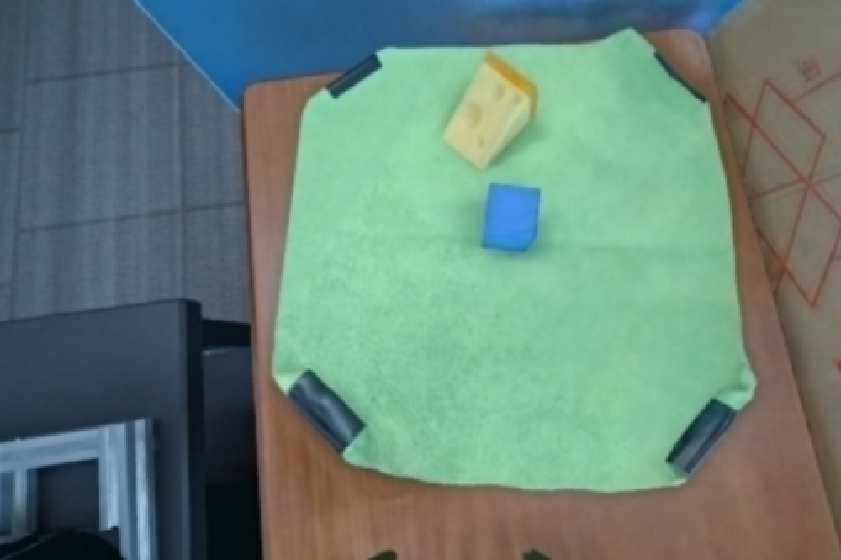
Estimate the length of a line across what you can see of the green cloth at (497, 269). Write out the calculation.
Real span: about 29.0 cm
Edges: (281, 287), (732, 250)
Span in the image = sqrt((732 - 281)^2 + (287 - 250)^2) = 453 px
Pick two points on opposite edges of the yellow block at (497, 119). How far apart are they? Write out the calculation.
Real span: about 4.1 cm
Edges: (464, 94), (516, 134)
Span in the image = sqrt((516 - 464)^2 + (134 - 94)^2) = 66 px
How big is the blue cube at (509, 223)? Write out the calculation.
Real span: about 3.7 cm
Edges: (507, 250), (514, 186)
Span in the image = sqrt((514 - 507)^2 + (250 - 186)^2) = 64 px
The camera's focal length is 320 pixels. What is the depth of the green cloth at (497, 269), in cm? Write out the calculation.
Depth = focal length * real span / span in the image = 320 * 29.0 / 453 = 20.5 cm
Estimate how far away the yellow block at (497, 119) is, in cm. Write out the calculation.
Depth = focal length * real span / span in the image = 320 * 4.1 / 66 = 19.9 cm
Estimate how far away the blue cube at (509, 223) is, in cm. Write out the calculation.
Depth = focal length * real span / span in the image = 320 * 3.7 / 64 = 18.5 cm
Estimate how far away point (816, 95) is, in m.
0.177
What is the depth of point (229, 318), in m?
0.910
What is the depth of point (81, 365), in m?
0.251
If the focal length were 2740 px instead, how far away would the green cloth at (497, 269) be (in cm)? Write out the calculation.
Depth = focal length * real span / span in the image = 2740 * 29.0 / 453 = 175.4 cm
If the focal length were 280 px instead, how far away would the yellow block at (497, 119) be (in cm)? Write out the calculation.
Depth = focal length * real span / span in the image = 280 * 4.1 / 66 = 17.4 cm
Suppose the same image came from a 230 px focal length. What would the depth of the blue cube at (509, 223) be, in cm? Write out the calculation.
Depth = focal length * real span / span in the image = 230 * 3.7 / 64 = 13.3 cm
